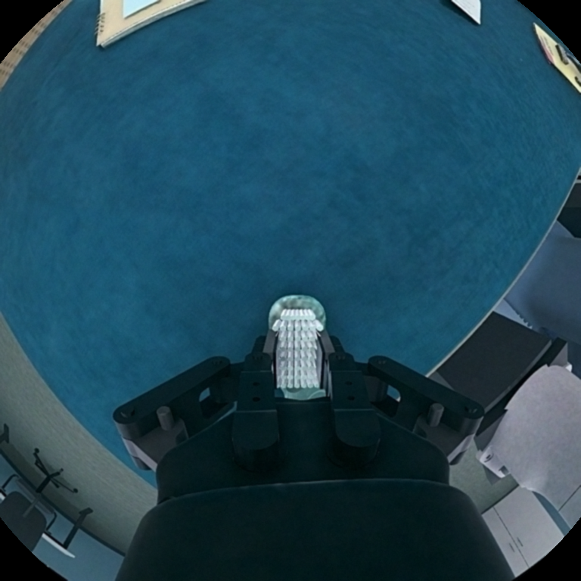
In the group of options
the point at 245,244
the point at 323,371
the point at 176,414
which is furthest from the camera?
the point at 245,244

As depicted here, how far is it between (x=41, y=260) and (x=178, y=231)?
177 millimetres

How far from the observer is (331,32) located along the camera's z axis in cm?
13.0

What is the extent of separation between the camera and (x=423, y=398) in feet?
0.263

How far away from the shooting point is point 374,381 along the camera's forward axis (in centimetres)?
10.5

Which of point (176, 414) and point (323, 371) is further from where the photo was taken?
point (323, 371)

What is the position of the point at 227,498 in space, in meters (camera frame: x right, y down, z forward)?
(-0.008, 0.027, 0.024)

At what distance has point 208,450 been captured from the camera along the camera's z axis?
5.8 centimetres

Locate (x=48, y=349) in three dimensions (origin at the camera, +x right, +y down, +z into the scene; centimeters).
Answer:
(-27.9, 6.8, 19.3)

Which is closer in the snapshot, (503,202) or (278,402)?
(278,402)

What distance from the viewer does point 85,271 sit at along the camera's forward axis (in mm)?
174

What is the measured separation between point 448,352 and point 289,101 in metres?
0.241

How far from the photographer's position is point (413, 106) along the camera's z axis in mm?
146

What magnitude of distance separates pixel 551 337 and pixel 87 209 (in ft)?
2.170

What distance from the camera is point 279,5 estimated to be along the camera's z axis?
0.121 metres

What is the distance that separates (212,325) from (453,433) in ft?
0.548

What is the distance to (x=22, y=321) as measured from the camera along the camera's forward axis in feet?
0.612

